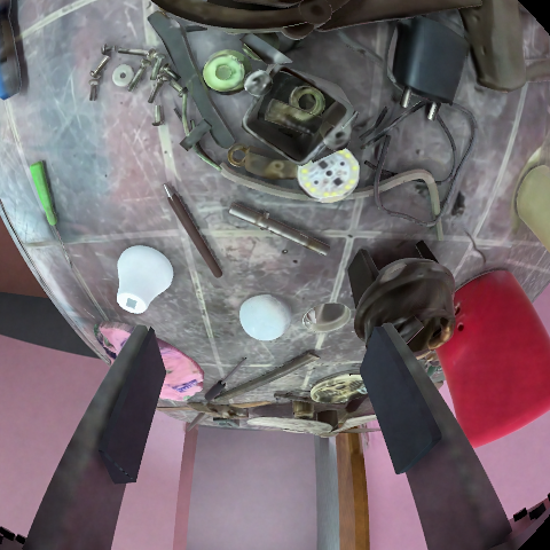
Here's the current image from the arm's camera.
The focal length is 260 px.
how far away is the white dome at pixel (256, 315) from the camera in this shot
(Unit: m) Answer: approx. 0.263 meters
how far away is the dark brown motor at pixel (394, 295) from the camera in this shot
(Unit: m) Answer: approx. 0.176 meters
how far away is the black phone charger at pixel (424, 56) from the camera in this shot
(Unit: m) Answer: approx. 0.091 meters
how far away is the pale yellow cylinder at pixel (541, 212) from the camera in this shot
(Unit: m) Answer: approx. 0.129 meters
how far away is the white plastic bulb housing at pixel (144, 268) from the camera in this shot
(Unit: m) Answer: approx. 0.222 meters
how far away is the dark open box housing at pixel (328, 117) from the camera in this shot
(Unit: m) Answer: approx. 0.119 meters
